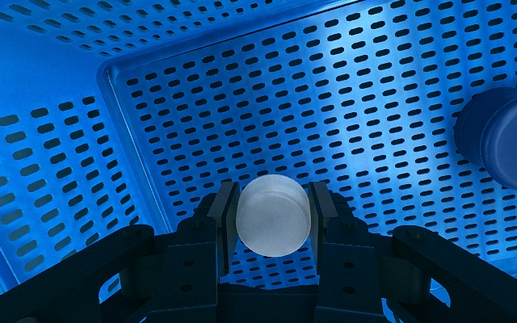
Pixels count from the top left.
distance from camera to the blue basket seen at (x=27, y=60) (cm)? 16.2 centimeters
to point at the blue basket seen at (x=27, y=60) how must the gripper move in left right and up down
Use cm. Left: 11.3 centimeters; up: 5.9 centimeters
